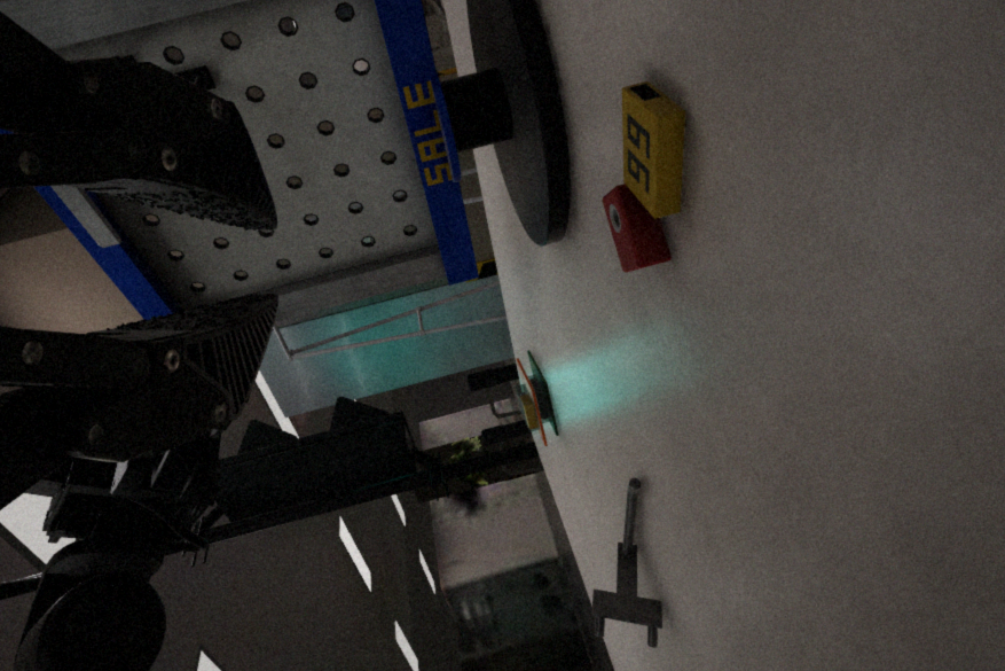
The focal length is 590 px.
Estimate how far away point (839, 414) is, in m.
0.11
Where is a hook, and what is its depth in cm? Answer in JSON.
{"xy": [618, 607], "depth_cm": 29.0}
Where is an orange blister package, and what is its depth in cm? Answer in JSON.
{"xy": [525, 403], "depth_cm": 50.3}
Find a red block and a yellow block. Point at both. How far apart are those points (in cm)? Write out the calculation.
Red block: at (643, 251), depth ≈ 16.2 cm
Yellow block: at (654, 114), depth ≈ 13.3 cm
Offset across the image ≈ 3.1 cm
Depth offset = 16.2 - 13.3 = 2.9 cm
Straight-line distance = √(offset across the image² + depth offset²) = √(3.1² + 2.9²) = 4.2 cm
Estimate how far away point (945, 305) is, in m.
0.08
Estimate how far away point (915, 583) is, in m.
0.10
